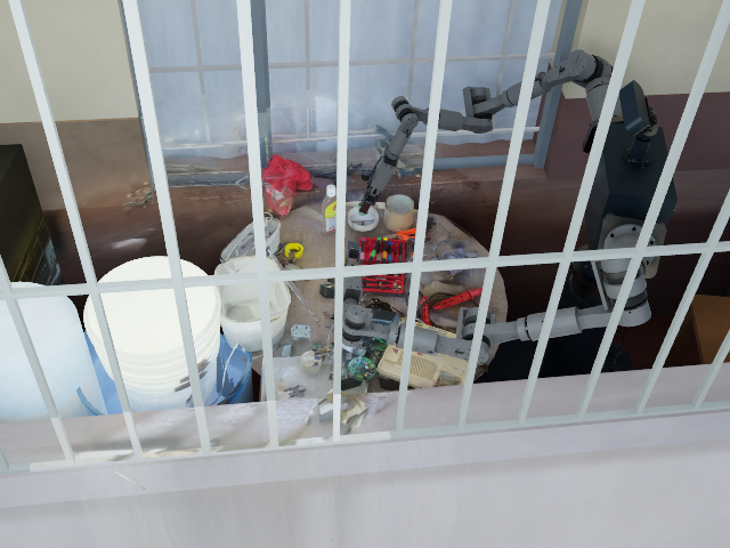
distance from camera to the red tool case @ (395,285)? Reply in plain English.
Looks like 2.60 m.

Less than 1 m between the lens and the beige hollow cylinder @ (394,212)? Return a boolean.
false

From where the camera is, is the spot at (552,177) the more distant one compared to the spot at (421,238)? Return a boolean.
true

